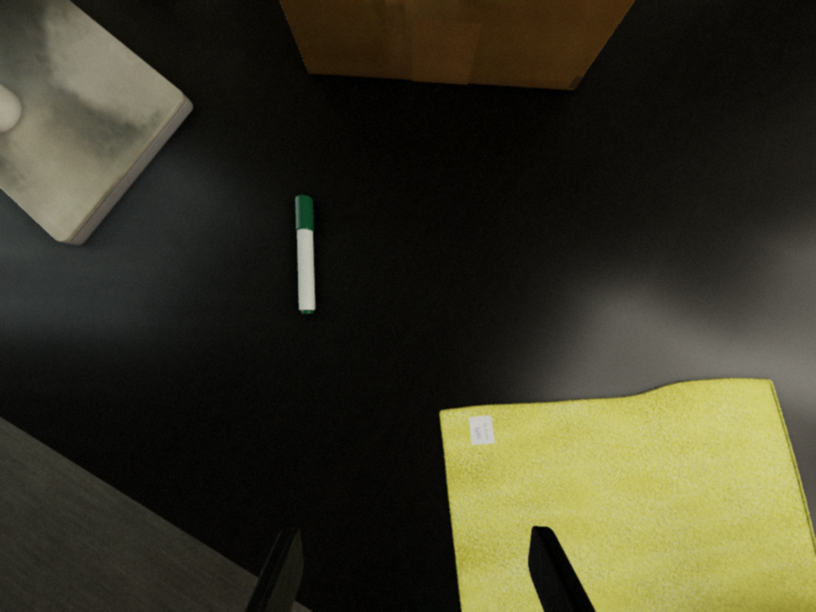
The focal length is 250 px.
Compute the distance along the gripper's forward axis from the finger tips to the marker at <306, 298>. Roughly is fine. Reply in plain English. 7 inches from the fingertips.
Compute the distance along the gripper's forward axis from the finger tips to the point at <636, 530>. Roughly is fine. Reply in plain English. 5 inches from the fingertips.
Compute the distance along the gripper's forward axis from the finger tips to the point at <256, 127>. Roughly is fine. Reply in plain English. 10 inches from the fingertips.
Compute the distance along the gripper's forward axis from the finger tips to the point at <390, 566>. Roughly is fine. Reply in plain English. 5 inches from the fingertips.
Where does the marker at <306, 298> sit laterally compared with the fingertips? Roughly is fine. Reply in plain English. 4 inches to the left.
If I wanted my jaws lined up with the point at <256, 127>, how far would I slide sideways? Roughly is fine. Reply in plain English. 7 inches to the left to line up with the point at <256, 127>.
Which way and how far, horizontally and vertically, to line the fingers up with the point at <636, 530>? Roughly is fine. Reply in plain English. 9 inches to the right and 7 inches down in the end effector's frame.
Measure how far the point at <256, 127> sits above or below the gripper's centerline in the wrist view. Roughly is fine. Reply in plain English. I'd say 10 inches up.
